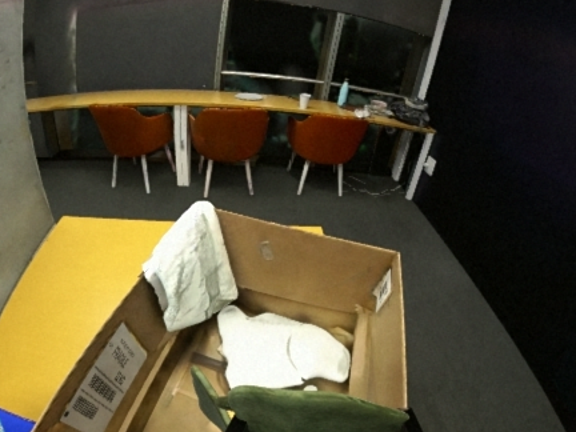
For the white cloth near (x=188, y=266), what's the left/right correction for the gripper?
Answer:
20.8 cm left
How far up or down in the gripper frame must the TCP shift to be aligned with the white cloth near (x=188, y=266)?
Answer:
3.7 cm up
